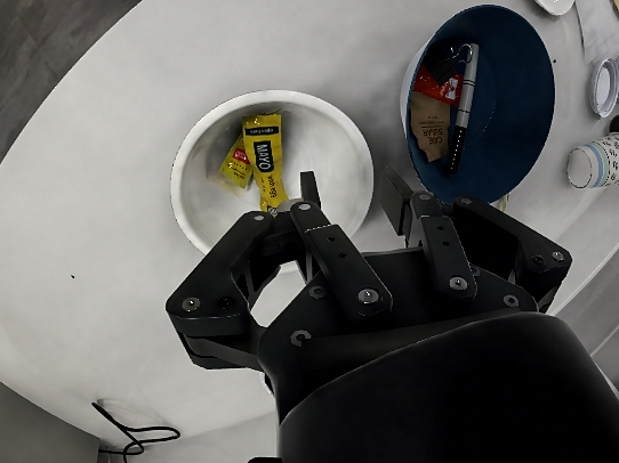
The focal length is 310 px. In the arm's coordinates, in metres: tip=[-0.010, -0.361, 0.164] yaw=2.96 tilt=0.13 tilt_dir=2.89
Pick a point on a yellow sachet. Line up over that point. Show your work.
Yellow sachet: at (258, 128)
Going straight down, the gripper lands at: (310, 135)
Gap right in the picture ≈ -0.043 m
Gap up in the picture ≈ 0.015 m
Picture right, in the arm's axes = (cos(yaw), sin(yaw)) = (cos(2.96), sin(2.96)) = (-0.984, 0.181)
Picture up, in the arm's axes = (-sin(yaw), cos(yaw)) = (-0.181, -0.984)
Move = gap right × picture right + gap up × picture up = -0.043 × (-0.984, 0.181) + 0.015 × (-0.181, -0.984) = (0.040, -0.023) m
Goal = tip + move = (-0.010, -0.361) + (0.040, -0.023) = (0.030, -0.384) m
Distance to move = √(0.040² + (-0.023)²) = 0.046 m
Lined up before moving (within 0.02 m)? 0.046 ≥ 0.02, so no
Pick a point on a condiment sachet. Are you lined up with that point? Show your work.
Condiment sachet: at (235, 163)
Going straight down, the gripper lands at: (310, 135)
Gap right in the picture ≈ -0.065 m
Gap up in the picture ≈ -0.017 m
Picture right, in the arm's axes = (cos(yaw), sin(yaw)) = (cos(2.96), sin(2.96)) = (-0.984, 0.181)
Picture up, in the arm's axes = (-sin(yaw), cos(yaw)) = (-0.181, -0.984)
Move = gap right × picture right + gap up × picture up = -0.065 × (-0.984, 0.181) + (-0.017) × (-0.181, -0.984) = (0.067, 0.005) m
Goal = tip + move = (-0.010, -0.361) + (0.067, 0.005) = (0.057, -0.356) m
Distance to move = √(0.067² + 0.005²) = 0.067 m
Lined up (within 0.02 m)? 0.067 ≥ 0.02, so no
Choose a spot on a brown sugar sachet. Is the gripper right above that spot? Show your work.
Brown sugar sachet: at (429, 119)
Going straight down, the gripper lands at: (310, 135)
Gap right in the picture ≈ 0.112 m
Gap up in the picture ≈ 0.008 m
Picture right, in the arm's axes = (cos(yaw), sin(yaw)) = (cos(2.96), sin(2.96)) = (-0.984, 0.181)
Picture up, in the arm's axes = (-sin(yaw), cos(yaw)) = (-0.181, -0.984)
Move = gap right × picture right + gap up × picture up = 0.112 × (-0.984, 0.181) + 0.008 × (-0.181, -0.984) = (-0.112, 0.012) m
Goal = tip + move = (-0.010, -0.361) + (-0.112, 0.012) = (-0.122, -0.349) m
Distance to move = √((-0.112)² + 0.012²) = 0.113 m
Lined up (within 0.02 m)? 0.113 ≥ 0.02, so no
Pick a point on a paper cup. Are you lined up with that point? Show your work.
Paper cup: at (601, 165)
Going straight down, the gripper lands at: (310, 135)
Gap right in the picture ≈ 0.411 m
Gap up in the picture ≈ -0.046 m
Picture right, in the arm's axes = (cos(yaw), sin(yaw)) = (cos(2.96), sin(2.96)) = (-0.984, 0.181)
Picture up, in the arm's axes = (-sin(yaw), cos(yaw)) = (-0.181, -0.984)
Move = gap right × picture right + gap up × picture up = 0.411 × (-0.984, 0.181) + (-0.046) × (-0.181, -0.984) = (-0.396, 0.120) m
Goal = tip + move = (-0.010, -0.361) + (-0.396, 0.120) = (-0.406, -0.241) m
Distance to move = √((-0.396)² + 0.120²) = 0.414 m
Lined up (within 0.02 m)? 0.414 ≥ 0.02, so no
